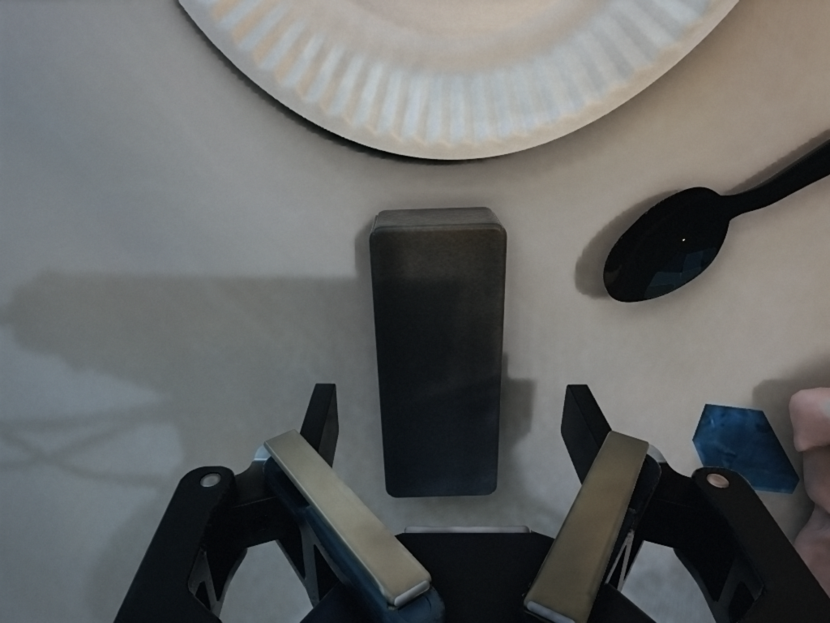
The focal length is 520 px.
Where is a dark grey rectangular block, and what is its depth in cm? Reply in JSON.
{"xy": [436, 387], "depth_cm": 21.6}
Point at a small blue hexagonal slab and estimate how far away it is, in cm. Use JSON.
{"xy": [750, 449], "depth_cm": 26.7}
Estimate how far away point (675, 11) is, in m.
0.18
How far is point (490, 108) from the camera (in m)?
0.19
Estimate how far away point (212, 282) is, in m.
0.23
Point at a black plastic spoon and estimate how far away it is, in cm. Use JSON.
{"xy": [643, 259], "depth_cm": 22.0}
